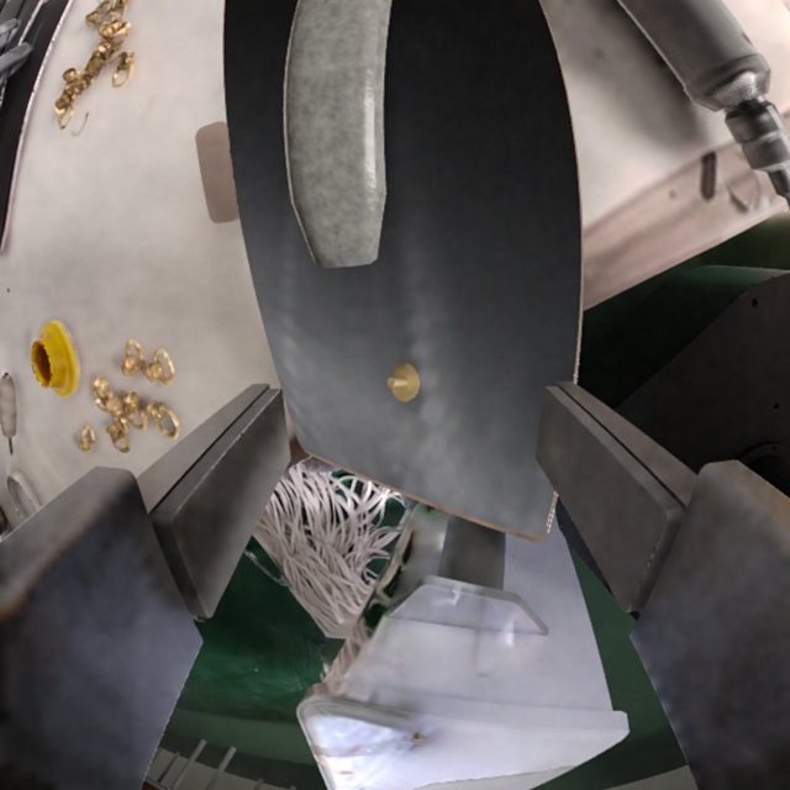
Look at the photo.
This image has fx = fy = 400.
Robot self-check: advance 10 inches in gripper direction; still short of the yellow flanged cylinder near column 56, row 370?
no
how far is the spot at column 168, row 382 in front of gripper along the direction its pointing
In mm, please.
It's 99 millimetres.
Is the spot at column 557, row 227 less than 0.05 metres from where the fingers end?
no
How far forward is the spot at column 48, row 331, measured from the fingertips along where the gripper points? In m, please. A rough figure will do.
Roughly 0.12 metres ahead of the tips.
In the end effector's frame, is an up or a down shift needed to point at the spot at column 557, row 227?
Move the gripper up.
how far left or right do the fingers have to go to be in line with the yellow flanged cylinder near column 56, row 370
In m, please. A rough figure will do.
Probably 0.23 metres to the left.
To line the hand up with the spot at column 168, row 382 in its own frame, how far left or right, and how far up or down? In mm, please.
It's 126 millimetres to the left and 21 millimetres down.
